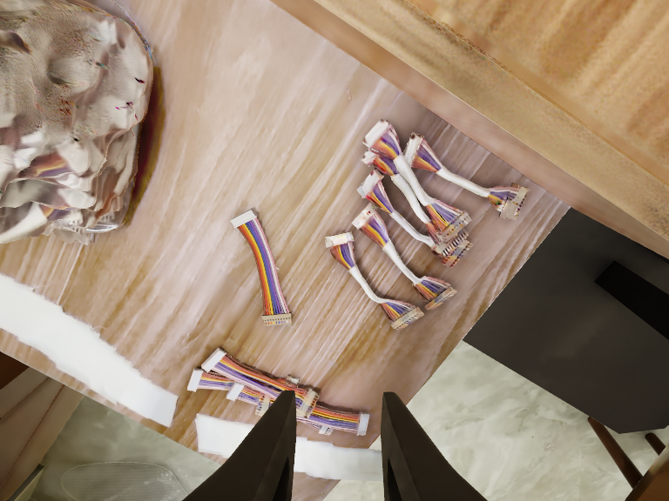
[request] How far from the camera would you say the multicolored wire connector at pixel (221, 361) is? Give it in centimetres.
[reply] 38.7 cm
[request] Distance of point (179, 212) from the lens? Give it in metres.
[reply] 0.347 m
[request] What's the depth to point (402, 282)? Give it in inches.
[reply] 13.9 in
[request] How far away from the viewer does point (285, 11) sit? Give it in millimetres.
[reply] 290 mm
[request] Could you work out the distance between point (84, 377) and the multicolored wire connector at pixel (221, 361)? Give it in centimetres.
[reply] 14.9 cm
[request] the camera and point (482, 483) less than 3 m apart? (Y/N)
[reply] Y
